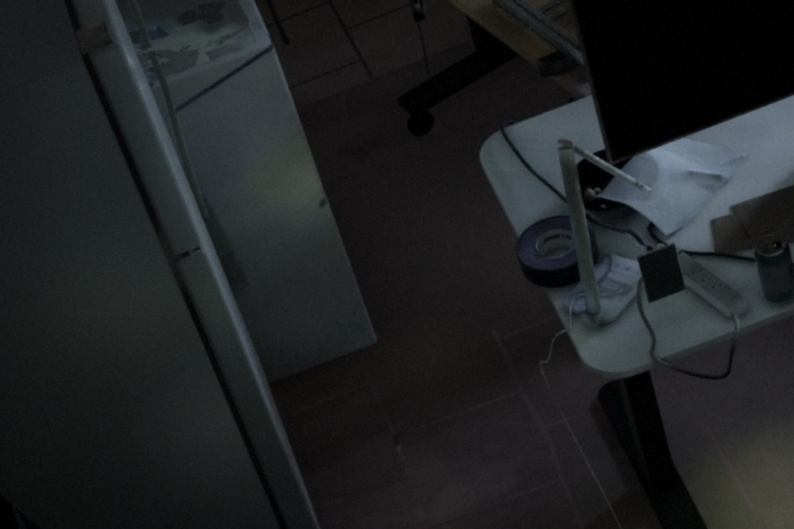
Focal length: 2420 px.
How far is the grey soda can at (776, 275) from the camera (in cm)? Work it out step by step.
Physical size ≈ 12.8 cm
Edges: (768, 234), (782, 302)
Apparent size = √((782 − 768)² + (302 − 234)²) = 69 px
Distance = focal length × physical size ÷ apparent size = 2420 × 12.8 ÷ 69 = 448.9 cm
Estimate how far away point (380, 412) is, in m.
5.562
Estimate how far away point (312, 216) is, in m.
5.450
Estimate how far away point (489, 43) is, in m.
6.174
